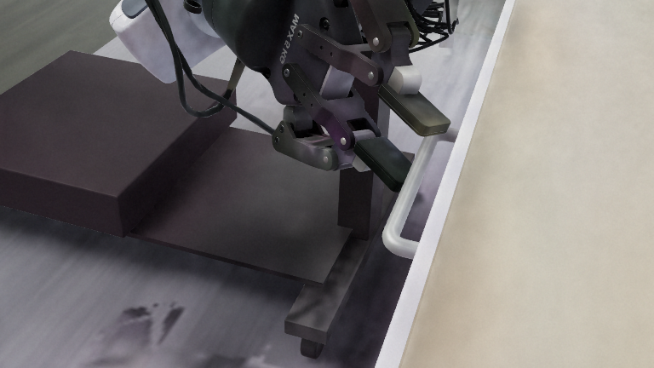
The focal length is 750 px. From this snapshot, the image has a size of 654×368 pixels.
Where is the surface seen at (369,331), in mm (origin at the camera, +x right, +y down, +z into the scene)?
(73, 257, 1302)

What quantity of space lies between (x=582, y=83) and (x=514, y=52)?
0.025m

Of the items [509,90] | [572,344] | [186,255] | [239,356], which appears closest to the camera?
[572,344]

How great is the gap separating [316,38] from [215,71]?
171.8cm

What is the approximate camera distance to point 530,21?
0.250 metres

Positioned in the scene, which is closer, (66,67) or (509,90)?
(509,90)

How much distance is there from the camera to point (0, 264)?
1.407m

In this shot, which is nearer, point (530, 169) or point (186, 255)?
point (530, 169)

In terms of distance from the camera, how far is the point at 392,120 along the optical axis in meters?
1.910

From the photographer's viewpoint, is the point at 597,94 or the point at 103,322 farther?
the point at 103,322

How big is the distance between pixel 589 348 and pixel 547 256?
2.4cm

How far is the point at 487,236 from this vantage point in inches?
6.08

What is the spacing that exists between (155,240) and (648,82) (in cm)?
116.2

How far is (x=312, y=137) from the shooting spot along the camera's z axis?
0.469 metres

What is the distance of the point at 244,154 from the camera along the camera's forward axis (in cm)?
153.5

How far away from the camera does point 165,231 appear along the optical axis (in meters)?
1.320

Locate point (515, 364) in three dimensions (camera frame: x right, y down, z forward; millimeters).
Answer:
(32, 30, 126)

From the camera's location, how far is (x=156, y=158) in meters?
1.350

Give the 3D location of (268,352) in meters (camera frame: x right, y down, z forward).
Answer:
(-0.098, 0.282, 1.254)

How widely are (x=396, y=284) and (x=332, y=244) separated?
17.8 centimetres

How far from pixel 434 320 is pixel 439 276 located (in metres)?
0.012

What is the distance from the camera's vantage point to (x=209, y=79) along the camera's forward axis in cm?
161.0

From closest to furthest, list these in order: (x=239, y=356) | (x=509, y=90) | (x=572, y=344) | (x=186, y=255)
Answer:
(x=572, y=344), (x=509, y=90), (x=239, y=356), (x=186, y=255)
